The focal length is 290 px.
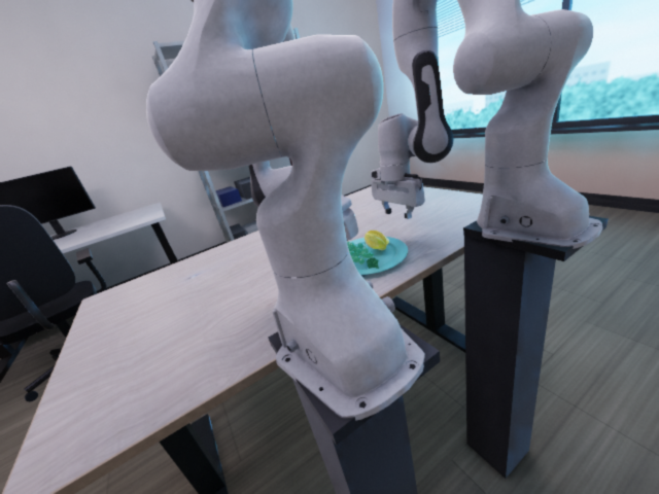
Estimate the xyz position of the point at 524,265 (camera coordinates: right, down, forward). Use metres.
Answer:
(0.407, 0.038, 0.607)

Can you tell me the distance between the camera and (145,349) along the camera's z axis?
0.739 metres

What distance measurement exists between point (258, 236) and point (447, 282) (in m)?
1.303

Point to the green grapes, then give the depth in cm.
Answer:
(374, 262), 83.7 cm

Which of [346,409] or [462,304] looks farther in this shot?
[462,304]

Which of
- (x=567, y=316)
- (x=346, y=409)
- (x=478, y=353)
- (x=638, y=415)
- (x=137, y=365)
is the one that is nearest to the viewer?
(x=346, y=409)

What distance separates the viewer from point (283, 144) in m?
0.308

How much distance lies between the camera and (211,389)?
0.577m

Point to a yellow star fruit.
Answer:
[375,241]

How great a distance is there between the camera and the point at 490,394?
0.851 meters

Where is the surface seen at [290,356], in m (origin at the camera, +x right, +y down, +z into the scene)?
(-0.057, 0.161, 0.427)

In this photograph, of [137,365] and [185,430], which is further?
[185,430]

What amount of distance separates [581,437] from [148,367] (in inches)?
54.64

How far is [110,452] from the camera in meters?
0.500

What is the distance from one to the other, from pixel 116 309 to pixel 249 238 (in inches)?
21.58

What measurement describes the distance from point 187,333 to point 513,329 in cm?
81.1

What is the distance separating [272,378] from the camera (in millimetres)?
1529

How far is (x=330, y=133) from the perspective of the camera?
29.6cm

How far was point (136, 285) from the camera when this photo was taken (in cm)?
110.7
